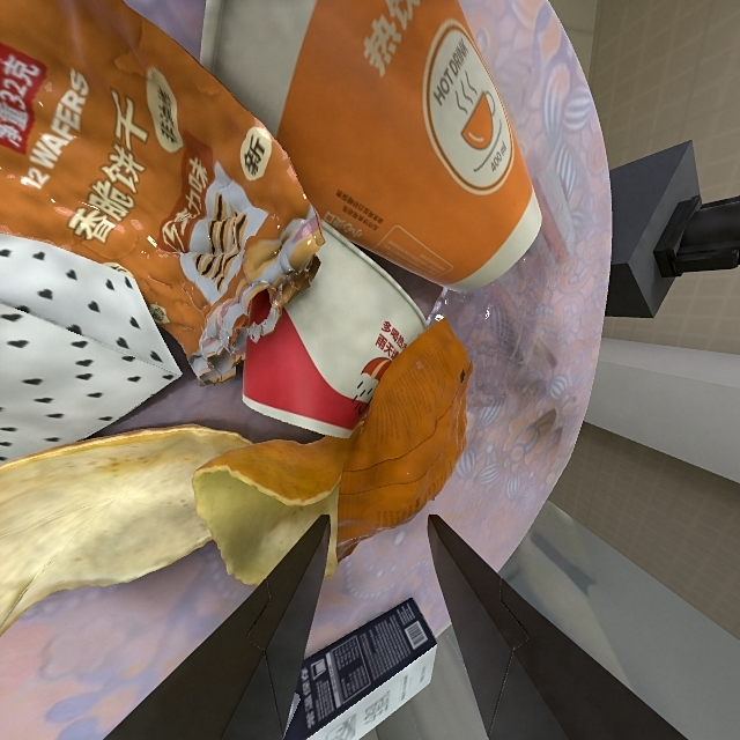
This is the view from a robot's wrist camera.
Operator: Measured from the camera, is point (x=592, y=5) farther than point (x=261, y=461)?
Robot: yes
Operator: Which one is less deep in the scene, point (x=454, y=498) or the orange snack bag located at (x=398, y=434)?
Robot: orange snack bag located at (x=398, y=434)
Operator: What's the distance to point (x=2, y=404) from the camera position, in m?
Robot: 0.074
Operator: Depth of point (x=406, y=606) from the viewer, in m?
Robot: 0.230
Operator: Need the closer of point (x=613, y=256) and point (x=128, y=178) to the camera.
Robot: point (x=128, y=178)
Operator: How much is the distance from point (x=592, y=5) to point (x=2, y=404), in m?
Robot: 1.994
